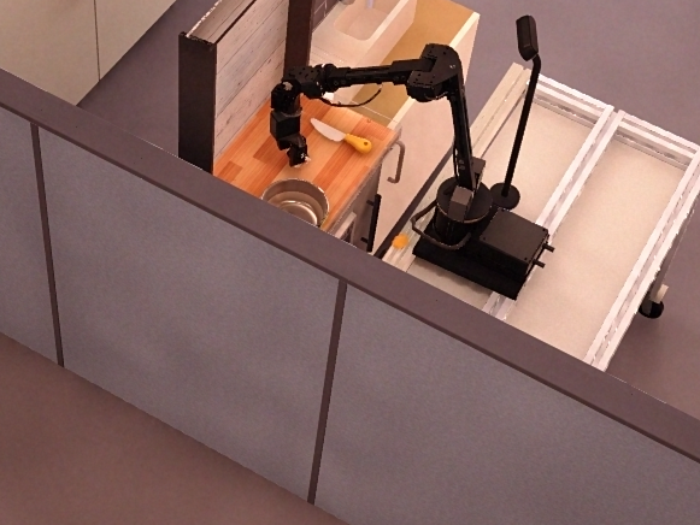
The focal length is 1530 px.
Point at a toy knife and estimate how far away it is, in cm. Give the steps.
Pixel: (319, 127)
Endpoints: (312, 124), (371, 148)
Apparent size = √((371 - 312)² + (148 - 124)²) = 64 px
Real size ≈ 12.4 cm
Depth = focal length · real size / apparent size = 1530 · 12.4 / 64 = 296.4 cm
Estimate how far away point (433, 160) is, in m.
3.388
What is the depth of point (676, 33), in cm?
383.1
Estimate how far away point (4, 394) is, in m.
3.018
